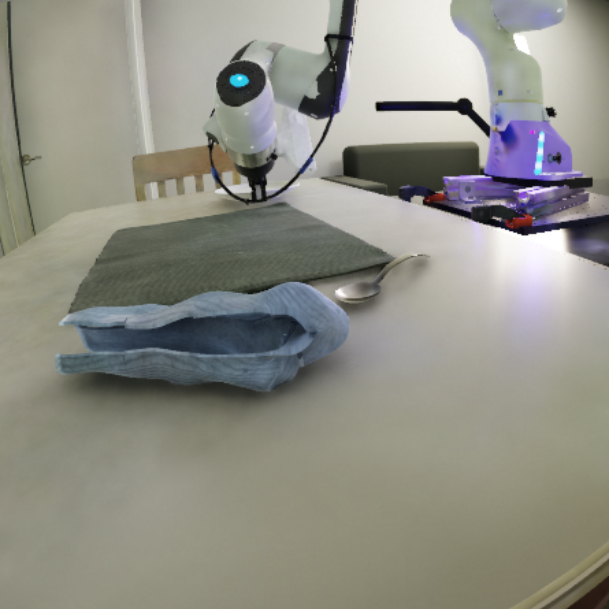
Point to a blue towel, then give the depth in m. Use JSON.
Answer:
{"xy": [292, 325], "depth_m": 0.239}

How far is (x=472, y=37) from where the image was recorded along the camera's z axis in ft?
2.097

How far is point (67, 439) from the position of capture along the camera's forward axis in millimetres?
187

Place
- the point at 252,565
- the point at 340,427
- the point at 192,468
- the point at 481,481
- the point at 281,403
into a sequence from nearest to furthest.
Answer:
the point at 252,565 < the point at 481,481 < the point at 192,468 < the point at 340,427 < the point at 281,403

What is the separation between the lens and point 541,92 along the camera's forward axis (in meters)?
0.611

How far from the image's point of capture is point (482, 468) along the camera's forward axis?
159mm

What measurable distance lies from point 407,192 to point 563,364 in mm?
629

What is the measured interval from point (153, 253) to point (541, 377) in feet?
1.512

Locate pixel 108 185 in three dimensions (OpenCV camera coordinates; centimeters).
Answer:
(-119.4, -71.5, 227.4)

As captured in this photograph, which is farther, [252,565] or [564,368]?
[564,368]

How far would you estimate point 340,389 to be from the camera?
0.226 meters

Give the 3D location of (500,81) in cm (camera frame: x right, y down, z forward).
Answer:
(36.3, -39.2, 62.1)

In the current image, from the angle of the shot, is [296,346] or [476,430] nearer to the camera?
[476,430]

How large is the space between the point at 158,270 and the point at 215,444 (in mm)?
302

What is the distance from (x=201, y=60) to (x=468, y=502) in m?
2.722

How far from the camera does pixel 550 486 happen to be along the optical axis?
0.464 feet

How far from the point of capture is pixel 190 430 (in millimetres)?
199

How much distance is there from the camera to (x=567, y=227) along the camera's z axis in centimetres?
59.6
